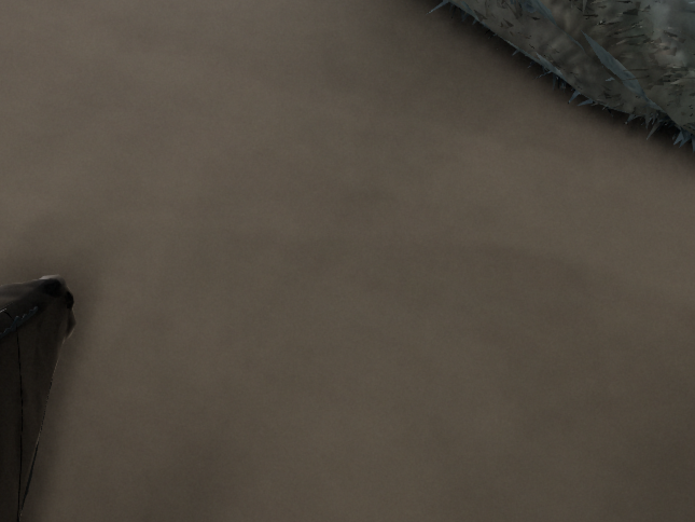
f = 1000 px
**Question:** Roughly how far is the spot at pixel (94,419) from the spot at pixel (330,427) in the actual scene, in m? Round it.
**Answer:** 0.03 metres

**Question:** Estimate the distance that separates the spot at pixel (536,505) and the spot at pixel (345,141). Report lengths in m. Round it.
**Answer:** 0.06 metres

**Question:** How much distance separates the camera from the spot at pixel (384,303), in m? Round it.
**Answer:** 0.12 metres

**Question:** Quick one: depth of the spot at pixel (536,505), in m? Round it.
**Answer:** 0.10 metres

